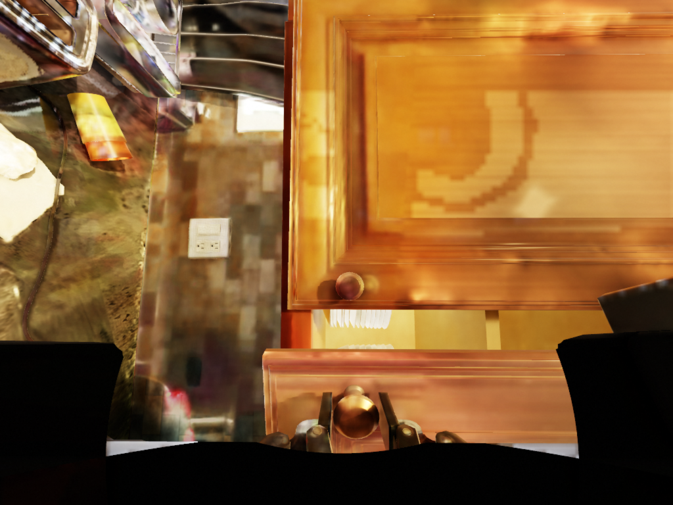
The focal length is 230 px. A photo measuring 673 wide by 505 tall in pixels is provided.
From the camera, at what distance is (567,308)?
0.896 feet

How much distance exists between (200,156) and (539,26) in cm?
79.7

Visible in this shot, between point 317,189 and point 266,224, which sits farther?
point 266,224

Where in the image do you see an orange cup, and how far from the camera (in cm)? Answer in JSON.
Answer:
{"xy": [108, 154], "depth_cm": 51.4}

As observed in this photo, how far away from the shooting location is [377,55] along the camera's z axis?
30.5cm

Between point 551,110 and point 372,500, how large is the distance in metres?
0.432

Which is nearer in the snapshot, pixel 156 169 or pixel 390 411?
pixel 390 411

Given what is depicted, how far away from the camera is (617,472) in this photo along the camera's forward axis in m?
0.010

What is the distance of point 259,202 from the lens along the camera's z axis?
2.293ft

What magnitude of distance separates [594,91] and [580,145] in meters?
0.076

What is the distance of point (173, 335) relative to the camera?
0.661 meters

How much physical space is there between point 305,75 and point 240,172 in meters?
0.483

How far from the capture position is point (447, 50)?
1.005 ft

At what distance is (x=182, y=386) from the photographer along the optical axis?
0.647 metres

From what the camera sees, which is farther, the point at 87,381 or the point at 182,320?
the point at 182,320

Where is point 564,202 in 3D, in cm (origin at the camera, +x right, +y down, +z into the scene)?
(27.5, -6.1, 28.2)

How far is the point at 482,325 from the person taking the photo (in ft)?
1.108

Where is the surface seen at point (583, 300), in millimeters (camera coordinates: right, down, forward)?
(285, 55, 269)
